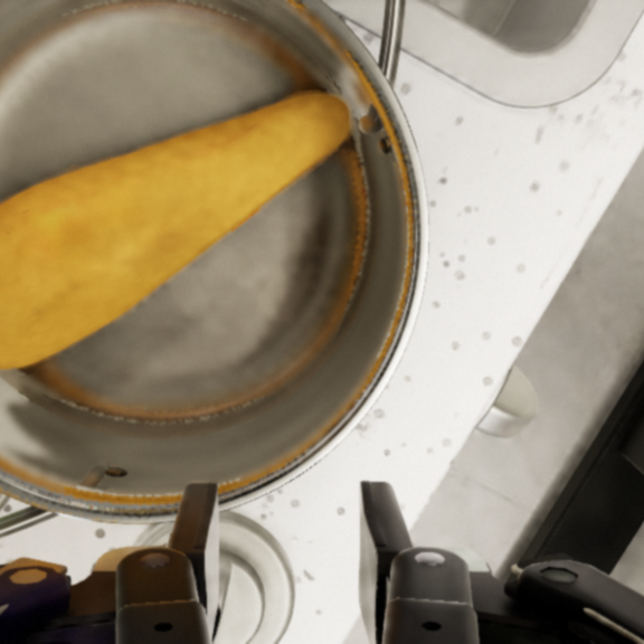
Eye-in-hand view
the carrot plush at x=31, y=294 L-R distance from jaws:
left by 5.9 centimetres
left or right from the jaws to the point at x=605, y=144:
right
sideways offset of the point at x=435, y=380 from fingertips:
right by 4.6 centimetres
Cam-frame TCP up/down to face the carrot plush:
up
the carrot plush depth along approach from the jaw tips:
3.8 centimetres
